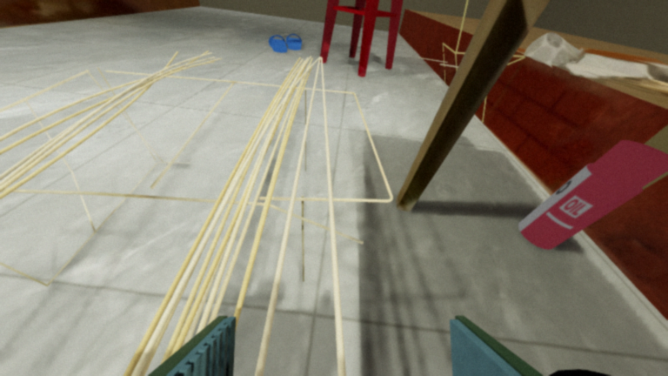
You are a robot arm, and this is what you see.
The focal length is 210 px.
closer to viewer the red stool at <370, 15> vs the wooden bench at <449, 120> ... wooden bench
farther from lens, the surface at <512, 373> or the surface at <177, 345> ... surface at <177, 345>
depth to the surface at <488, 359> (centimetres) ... 6.2
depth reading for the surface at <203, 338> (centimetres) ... 6.9
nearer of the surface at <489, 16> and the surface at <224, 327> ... surface at <224, 327>
